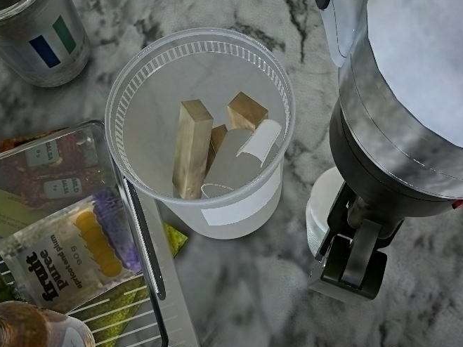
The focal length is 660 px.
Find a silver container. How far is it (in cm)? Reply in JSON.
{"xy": [53, 39], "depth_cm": 51.0}
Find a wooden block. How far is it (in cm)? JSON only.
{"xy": [187, 156], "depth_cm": 48.1}
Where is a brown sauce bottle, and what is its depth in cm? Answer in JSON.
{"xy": [7, 330], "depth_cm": 37.5}
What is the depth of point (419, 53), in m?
0.178
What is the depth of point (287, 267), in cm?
50.0
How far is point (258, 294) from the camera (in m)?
0.496
